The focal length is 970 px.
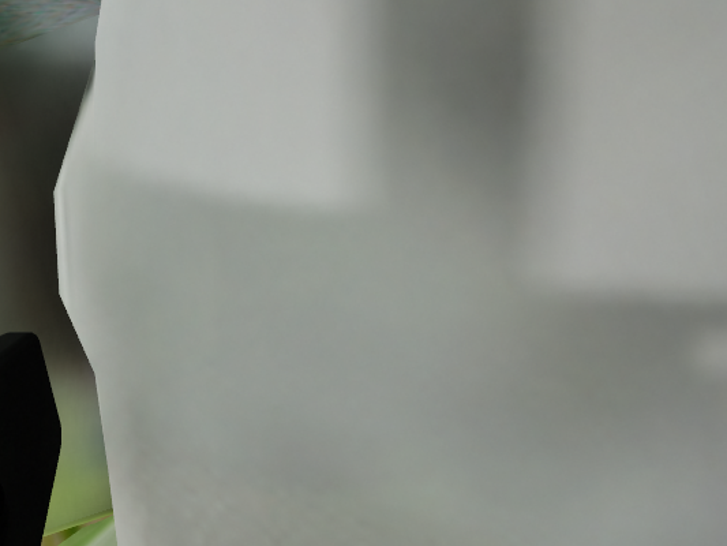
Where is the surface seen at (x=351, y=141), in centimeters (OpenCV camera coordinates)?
(-0.1, -1.0, 7.7)

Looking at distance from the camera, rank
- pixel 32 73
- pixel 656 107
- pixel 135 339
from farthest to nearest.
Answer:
1. pixel 32 73
2. pixel 135 339
3. pixel 656 107

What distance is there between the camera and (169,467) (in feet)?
0.317

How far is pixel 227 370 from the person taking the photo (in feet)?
0.294

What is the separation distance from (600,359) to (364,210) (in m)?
0.023

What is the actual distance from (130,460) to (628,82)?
0.062 metres

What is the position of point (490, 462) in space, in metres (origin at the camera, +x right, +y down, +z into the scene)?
(0.011, 0.017, 0.086)

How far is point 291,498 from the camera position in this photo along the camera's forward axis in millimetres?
93

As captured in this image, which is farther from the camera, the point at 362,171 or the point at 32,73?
the point at 32,73

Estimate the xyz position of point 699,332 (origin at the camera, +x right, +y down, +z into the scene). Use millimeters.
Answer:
(27, 5, 76)

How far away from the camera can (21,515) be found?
0.295ft

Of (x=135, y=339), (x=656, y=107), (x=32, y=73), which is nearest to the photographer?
(x=656, y=107)

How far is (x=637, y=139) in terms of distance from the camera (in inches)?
2.87

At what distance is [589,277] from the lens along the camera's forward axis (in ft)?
0.251

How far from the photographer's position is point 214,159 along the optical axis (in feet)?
0.268

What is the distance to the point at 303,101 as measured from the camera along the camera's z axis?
0.076 m

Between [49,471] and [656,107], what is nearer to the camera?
[656,107]

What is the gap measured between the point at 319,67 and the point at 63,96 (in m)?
0.068

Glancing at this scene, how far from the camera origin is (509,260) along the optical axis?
3.05 inches

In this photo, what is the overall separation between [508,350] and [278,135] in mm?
26

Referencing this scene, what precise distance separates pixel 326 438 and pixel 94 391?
5.5cm

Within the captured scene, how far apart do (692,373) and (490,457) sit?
0.063 feet

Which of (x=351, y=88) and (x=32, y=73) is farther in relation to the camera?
(x=32, y=73)
